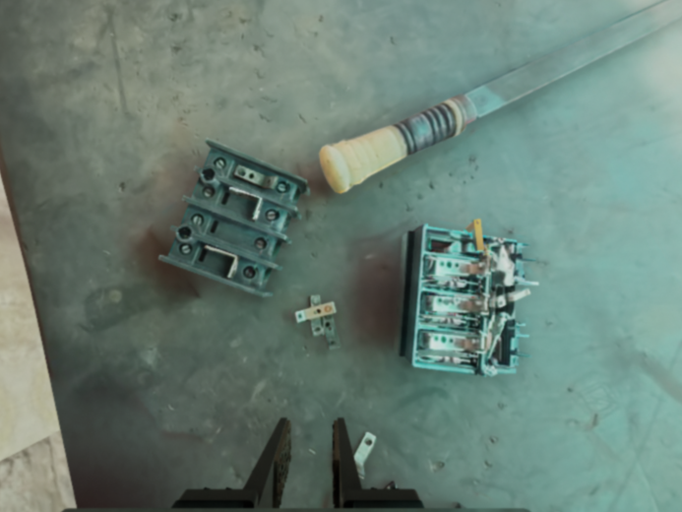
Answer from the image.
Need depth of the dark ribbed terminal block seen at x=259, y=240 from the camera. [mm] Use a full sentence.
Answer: Seen from the camera, the dark ribbed terminal block seen at x=259, y=240 lies at a depth of 209 millimetres.
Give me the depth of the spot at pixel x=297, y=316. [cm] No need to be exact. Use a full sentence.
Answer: The camera is separated from the spot at pixel x=297, y=316 by 22 centimetres.
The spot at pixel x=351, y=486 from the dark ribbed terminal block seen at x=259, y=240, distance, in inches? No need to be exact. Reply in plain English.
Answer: Straight-line distance, the spot at pixel x=351, y=486 to the dark ribbed terminal block seen at x=259, y=240: 6 inches.
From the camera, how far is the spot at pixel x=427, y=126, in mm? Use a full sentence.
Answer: The distance between the lens and the spot at pixel x=427, y=126 is 213 millimetres.
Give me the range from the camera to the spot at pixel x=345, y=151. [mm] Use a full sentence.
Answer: From the viewpoint of this photo, the spot at pixel x=345, y=151 is 206 millimetres away.
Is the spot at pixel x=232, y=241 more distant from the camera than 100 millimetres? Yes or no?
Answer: Yes
